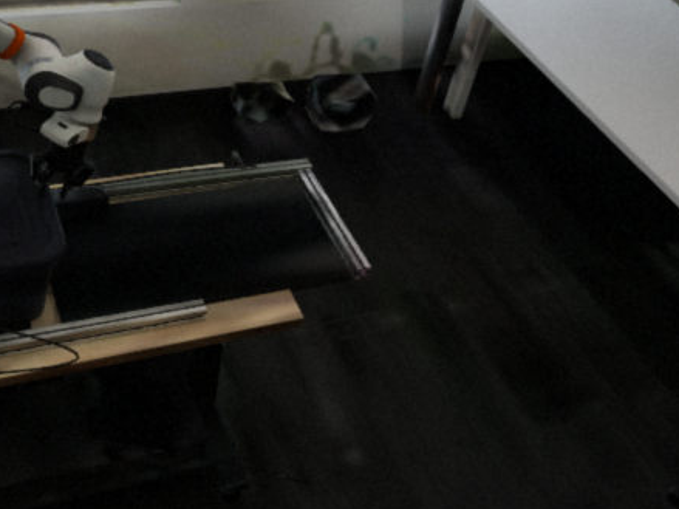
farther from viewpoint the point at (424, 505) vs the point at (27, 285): the point at (424, 505)
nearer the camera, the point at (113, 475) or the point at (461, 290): the point at (113, 475)
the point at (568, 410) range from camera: 3.13 m
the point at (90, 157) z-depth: 3.66 m
